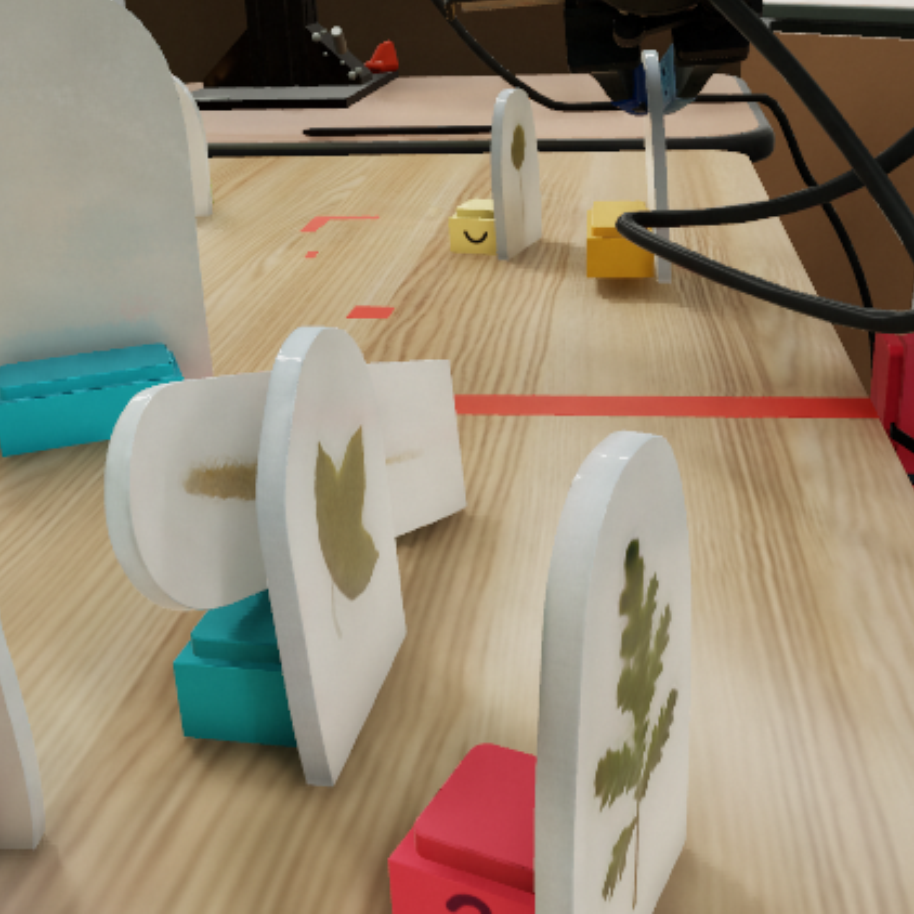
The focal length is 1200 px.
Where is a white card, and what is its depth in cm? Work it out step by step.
Location: (267, 663)
Opposite edges: (258, 742), (374, 396)
Size in the image = √((374 − 258)² + (742 − 396)²) = 365 px
Physical size ≈ 8.0 cm
Distance = focal length × physical size ÷ size in the image = 1200 × 8.0 ÷ 365 = 26.3 cm
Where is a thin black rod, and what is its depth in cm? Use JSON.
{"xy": [312, 131], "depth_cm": 99.9}
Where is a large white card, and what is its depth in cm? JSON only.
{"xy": [24, 157], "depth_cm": 41.3}
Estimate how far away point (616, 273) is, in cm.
57.0
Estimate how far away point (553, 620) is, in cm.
16.1
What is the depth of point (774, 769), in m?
0.248
